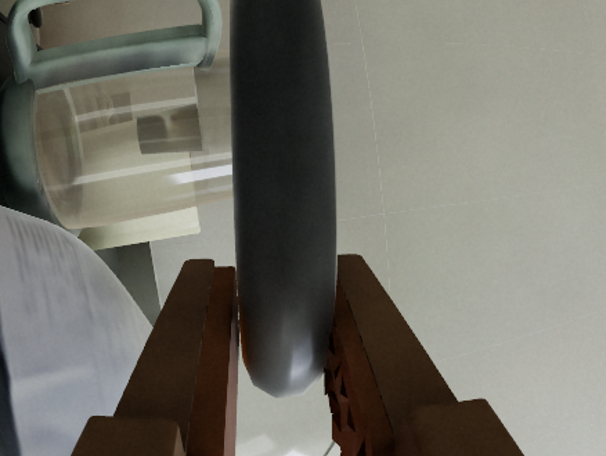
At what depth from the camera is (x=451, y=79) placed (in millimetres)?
797

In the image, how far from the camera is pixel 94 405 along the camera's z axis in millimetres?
232

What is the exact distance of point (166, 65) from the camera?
301 millimetres

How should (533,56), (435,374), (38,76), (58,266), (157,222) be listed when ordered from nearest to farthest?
(435,374), (58,266), (38,76), (157,222), (533,56)

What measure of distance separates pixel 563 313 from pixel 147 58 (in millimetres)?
989

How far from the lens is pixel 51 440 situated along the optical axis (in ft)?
0.611

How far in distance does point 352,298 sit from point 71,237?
27.8 cm

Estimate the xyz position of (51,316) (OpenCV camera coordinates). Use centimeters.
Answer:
(-13.6, 4.8, 22.1)

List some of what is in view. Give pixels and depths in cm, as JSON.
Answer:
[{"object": "dark grey scissors", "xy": [282, 297], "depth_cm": 4.7}]

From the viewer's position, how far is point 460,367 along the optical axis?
86.5cm

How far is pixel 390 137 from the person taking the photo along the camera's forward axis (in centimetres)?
78.1

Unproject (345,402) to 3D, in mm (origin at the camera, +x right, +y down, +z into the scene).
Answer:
(4, 17, 44)

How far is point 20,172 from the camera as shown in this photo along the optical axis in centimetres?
26.7

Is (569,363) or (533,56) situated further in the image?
(569,363)

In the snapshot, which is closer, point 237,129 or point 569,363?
point 237,129

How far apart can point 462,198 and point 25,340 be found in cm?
77.5

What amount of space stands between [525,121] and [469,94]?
0.469ft

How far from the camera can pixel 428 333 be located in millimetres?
838
